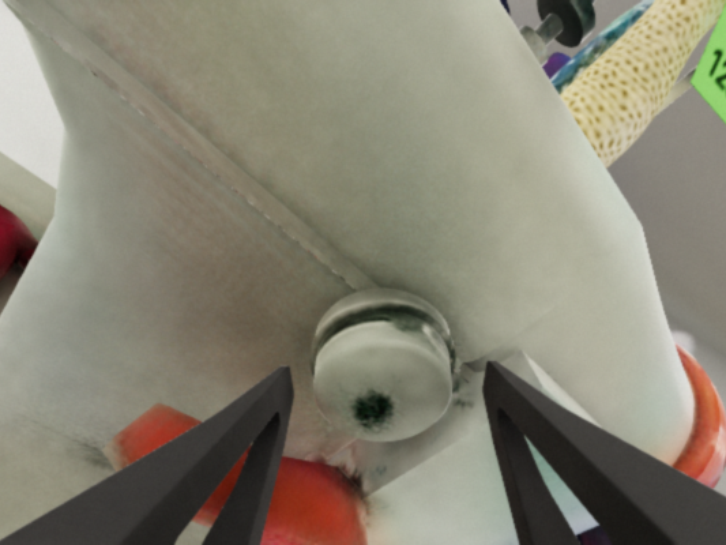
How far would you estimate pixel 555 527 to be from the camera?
0.08 m

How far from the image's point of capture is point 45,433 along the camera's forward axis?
16.0 centimetres

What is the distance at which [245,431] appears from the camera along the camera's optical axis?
0.08 meters

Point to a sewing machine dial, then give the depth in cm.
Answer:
(401,363), 9.8 cm

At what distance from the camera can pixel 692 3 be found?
9.79 inches

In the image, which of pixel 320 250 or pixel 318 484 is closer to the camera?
pixel 320 250

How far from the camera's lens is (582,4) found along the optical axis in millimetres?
85

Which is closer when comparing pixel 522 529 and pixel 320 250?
pixel 522 529

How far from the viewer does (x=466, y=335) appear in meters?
0.12

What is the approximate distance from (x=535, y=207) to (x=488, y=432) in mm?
84

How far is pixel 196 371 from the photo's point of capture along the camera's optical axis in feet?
0.46

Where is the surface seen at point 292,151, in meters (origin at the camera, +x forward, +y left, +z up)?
(0.095, 0.020, 0.035)

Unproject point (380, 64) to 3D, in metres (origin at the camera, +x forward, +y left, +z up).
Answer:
(0.085, -0.005, 0.055)

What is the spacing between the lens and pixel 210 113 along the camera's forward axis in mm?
92

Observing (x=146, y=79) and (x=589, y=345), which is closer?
(x=146, y=79)

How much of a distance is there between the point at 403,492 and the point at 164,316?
121mm

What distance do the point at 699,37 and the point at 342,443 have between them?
434 millimetres

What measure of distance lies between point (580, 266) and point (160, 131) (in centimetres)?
14.2
